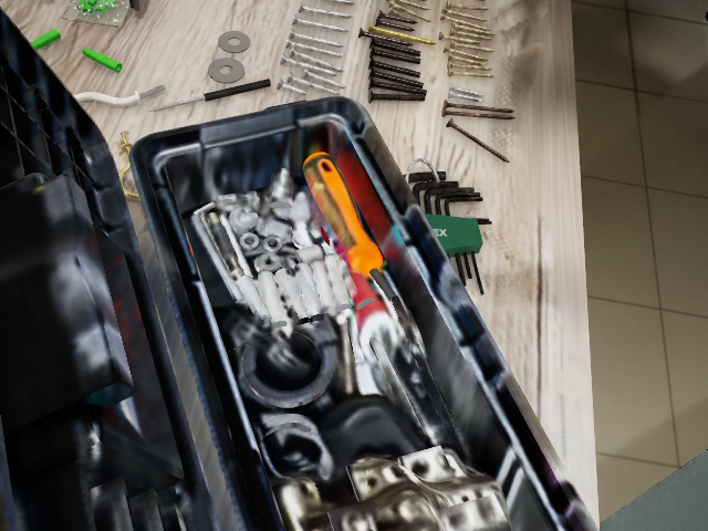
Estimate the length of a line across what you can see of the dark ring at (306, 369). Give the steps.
True size ≈ 3.6 cm
Edges: (293, 330), (317, 403)
Size in pixels = sqrt((317 - 293)^2 + (403 - 330)^2) = 77 px
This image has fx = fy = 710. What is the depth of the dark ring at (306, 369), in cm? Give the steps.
Depth = focal length * true size / size in pixels = 710 * 3.6 / 77 = 33.2 cm
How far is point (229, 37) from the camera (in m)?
0.49
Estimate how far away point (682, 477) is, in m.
0.78
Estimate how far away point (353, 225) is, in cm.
34.9
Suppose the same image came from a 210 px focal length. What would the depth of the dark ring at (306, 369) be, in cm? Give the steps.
Depth = focal length * true size / size in pixels = 210 * 3.6 / 77 = 9.8 cm
